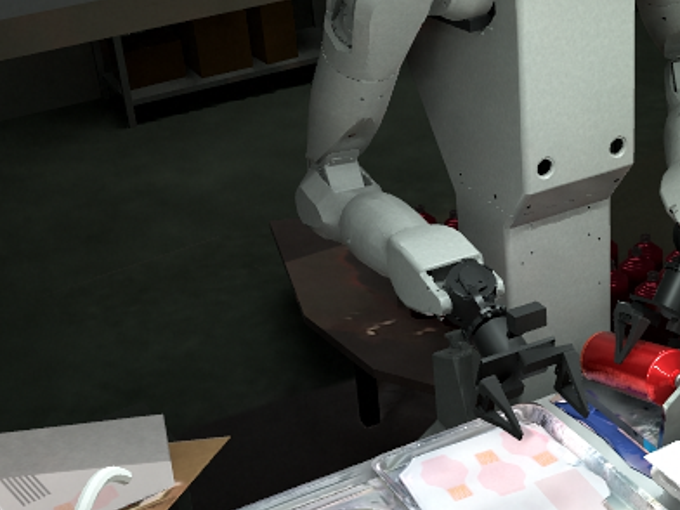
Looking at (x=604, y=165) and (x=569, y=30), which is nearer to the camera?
(x=569, y=30)

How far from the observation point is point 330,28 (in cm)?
177.7

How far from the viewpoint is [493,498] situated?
1.74 metres

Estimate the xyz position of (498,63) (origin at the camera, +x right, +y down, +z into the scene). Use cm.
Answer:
(21.4, -25.8, 174.9)

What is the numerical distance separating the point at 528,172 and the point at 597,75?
161mm

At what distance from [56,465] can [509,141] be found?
1.02m

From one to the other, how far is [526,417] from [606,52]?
0.55 m

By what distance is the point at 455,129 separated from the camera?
1927 millimetres

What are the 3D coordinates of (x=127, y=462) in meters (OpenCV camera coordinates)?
(-0.366, 0.358, 2.271)

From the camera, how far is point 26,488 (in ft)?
7.31

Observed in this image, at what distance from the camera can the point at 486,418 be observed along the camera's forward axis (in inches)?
61.10

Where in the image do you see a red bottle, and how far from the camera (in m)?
(654, 373), 1.775 m

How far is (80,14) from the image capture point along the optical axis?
1.01 meters

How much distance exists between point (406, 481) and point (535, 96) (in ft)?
1.82

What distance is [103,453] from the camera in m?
2.30

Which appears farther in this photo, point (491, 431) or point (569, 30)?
point (491, 431)

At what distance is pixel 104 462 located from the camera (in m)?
2.28
